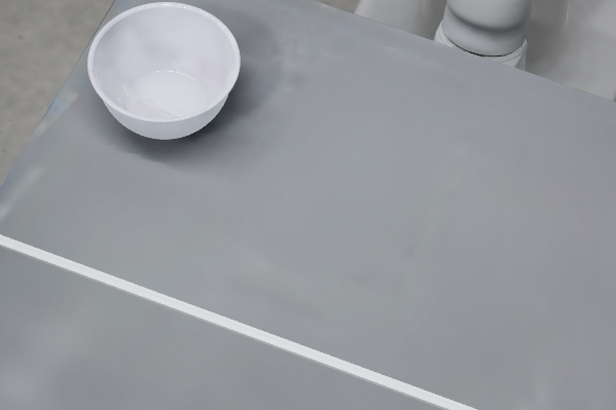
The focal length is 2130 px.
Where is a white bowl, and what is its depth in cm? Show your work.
Location: (155, 72)
Endpoints: (114, 116), (214, 16)
Span in pixels = √((214 - 114)² + (116 - 16)²) = 141 px
Actual span ≈ 12.6 cm
Depth = focal length · actual span / span in pixels = 2130 · 12.6 / 141 = 190.3 cm
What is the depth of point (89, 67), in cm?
179.0
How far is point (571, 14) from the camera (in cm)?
266.5
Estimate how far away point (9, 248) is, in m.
1.028
